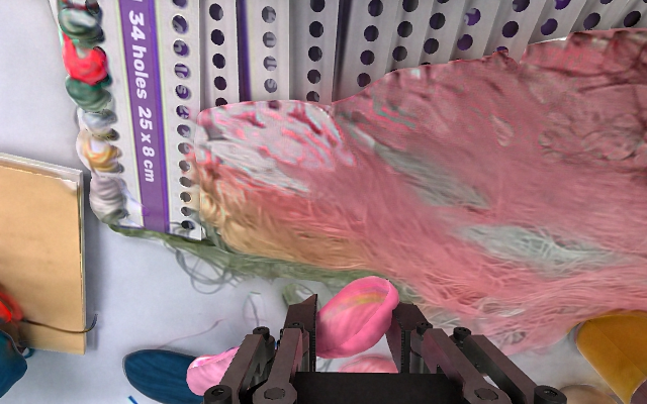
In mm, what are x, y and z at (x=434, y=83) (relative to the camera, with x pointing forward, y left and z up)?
(215, -71, 76)

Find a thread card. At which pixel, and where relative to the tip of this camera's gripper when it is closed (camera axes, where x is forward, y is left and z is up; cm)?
(298,56), offset (2.2, 3.0, 15.0)

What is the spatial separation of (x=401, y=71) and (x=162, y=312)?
1.033 feet

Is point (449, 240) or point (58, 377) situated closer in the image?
point (449, 240)

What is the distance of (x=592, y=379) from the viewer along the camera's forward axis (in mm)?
419

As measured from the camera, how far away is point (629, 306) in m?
0.34

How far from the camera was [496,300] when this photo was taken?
0.33m

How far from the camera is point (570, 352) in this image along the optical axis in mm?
395

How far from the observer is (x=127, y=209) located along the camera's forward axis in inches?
10.99

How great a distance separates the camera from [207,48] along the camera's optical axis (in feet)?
0.71

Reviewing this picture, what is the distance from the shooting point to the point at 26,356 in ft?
1.17

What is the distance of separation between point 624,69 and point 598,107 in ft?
0.08

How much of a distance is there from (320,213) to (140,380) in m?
0.28

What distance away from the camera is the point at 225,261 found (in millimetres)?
313

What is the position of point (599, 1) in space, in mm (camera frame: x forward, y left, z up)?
(199, -164, 119)

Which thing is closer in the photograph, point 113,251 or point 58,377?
point 113,251
